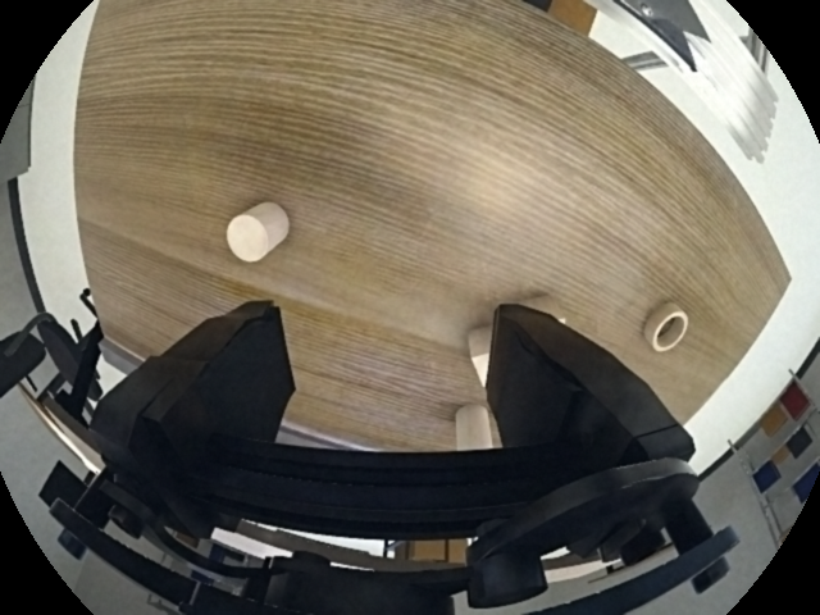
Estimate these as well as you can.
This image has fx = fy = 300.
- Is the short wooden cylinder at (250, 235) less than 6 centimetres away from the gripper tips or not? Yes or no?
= no
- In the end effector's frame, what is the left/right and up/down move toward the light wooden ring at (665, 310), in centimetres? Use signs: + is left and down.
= [-21.1, +3.4]
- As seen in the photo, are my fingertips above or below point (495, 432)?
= above
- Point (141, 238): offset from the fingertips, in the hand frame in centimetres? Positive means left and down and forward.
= [+22.7, -2.3, +12.8]
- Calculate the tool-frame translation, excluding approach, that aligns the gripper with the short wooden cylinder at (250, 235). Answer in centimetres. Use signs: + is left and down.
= [+8.4, -1.8]
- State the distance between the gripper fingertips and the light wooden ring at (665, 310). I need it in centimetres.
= 23.8
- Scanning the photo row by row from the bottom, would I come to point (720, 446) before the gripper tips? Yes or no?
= yes
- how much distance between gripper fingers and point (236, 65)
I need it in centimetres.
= 19.3
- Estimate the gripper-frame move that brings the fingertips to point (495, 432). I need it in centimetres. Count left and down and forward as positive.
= [-9.0, +18.3, +14.7]
